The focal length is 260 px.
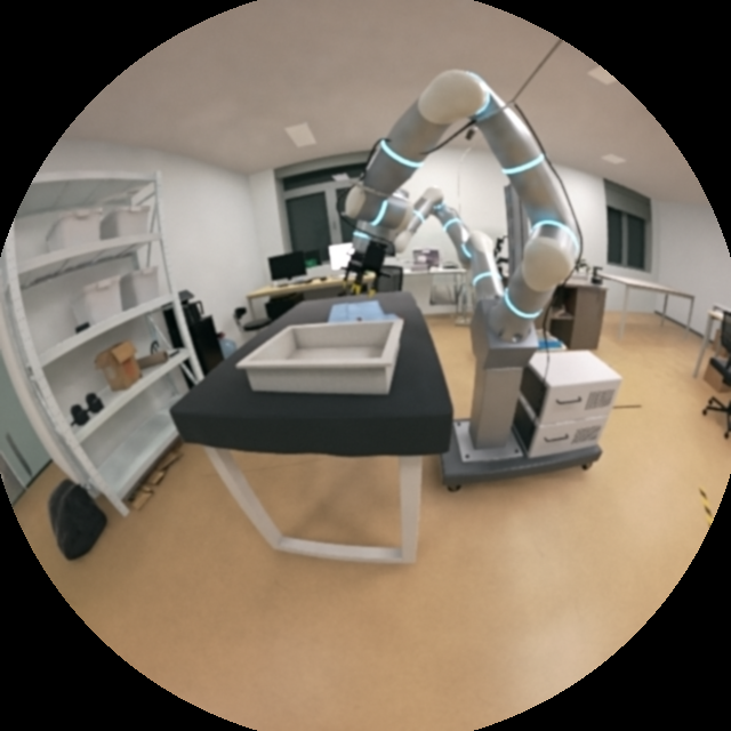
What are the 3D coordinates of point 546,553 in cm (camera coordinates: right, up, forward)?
(71.7, -74.4, 67.3)

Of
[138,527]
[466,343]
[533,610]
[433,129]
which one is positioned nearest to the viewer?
[433,129]

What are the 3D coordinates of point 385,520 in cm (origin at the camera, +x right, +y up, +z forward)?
(8.6, -66.8, 99.8)

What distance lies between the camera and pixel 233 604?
61.8 centimetres

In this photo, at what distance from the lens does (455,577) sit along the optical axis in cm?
70.4

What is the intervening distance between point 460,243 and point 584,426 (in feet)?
3.401

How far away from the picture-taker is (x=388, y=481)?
1.200 m

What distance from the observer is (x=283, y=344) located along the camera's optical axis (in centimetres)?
72.2

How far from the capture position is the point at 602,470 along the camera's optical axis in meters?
0.918

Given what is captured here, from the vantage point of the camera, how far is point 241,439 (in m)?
0.517

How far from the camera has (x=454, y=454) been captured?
3.612 feet

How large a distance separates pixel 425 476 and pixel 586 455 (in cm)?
82.5

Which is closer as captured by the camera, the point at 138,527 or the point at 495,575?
the point at 495,575

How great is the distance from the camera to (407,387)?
0.528m

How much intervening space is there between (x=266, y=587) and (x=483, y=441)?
1.100m

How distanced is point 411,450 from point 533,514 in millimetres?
901

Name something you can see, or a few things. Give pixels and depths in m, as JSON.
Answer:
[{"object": "carton", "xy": [119, 356], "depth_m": 1.069}, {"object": "tub", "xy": [345, 364], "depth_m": 0.489}]

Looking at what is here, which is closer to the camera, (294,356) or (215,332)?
(294,356)
